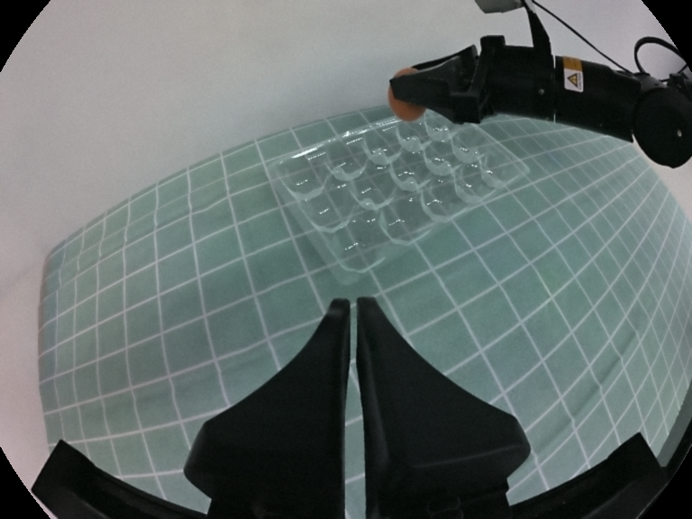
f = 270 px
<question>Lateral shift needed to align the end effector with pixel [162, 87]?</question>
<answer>left 0.195 metres</answer>
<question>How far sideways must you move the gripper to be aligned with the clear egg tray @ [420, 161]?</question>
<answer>right 0.073 metres</answer>
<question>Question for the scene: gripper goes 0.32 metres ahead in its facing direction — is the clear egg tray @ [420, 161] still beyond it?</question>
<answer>no</answer>
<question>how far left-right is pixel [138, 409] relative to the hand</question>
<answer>left 0.178 metres</answer>
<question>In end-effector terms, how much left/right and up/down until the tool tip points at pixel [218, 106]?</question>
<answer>left 0.148 metres / up 0.117 metres</answer>
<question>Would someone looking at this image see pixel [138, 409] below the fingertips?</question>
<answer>yes</answer>
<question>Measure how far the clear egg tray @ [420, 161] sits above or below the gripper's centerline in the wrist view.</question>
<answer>up 0.046 metres</answer>
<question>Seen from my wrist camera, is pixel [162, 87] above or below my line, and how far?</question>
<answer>up 0.144 metres</answer>
